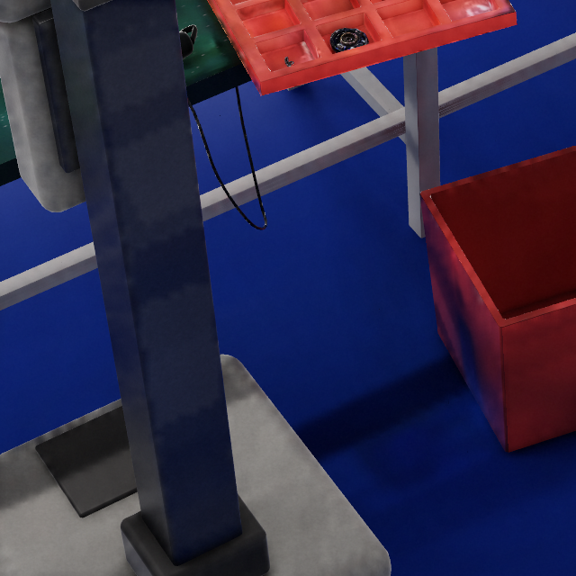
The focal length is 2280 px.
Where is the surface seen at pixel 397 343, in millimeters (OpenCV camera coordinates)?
(172, 87, 3574)

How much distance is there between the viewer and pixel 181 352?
2.685 meters

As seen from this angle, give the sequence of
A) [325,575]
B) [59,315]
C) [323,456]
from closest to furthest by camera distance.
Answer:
1. [325,575]
2. [323,456]
3. [59,315]

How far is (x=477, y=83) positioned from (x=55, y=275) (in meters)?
0.758

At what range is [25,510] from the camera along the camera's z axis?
313.6cm

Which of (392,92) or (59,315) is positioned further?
(392,92)

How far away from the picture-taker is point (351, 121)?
155.18 inches

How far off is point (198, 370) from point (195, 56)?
17.58 inches

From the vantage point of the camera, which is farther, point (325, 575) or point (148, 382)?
point (325, 575)

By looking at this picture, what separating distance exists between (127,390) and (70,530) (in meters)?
0.398

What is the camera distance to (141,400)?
2738 millimetres

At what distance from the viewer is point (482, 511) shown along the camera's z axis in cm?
333.2

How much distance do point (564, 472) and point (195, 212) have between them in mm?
1036

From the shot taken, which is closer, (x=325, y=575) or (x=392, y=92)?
(x=325, y=575)

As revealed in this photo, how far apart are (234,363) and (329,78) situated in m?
0.875

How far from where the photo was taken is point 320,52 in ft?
9.463

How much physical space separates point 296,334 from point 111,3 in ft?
4.500

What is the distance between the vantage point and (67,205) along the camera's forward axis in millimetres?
2634

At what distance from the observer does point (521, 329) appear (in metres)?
3.196

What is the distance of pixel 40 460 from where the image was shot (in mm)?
3197

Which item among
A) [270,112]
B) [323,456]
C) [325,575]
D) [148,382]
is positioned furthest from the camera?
[270,112]

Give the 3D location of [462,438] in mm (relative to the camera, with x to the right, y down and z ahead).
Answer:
(263, 227, 3431)

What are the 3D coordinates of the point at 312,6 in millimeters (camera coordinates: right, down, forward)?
(32, -368, 2976)
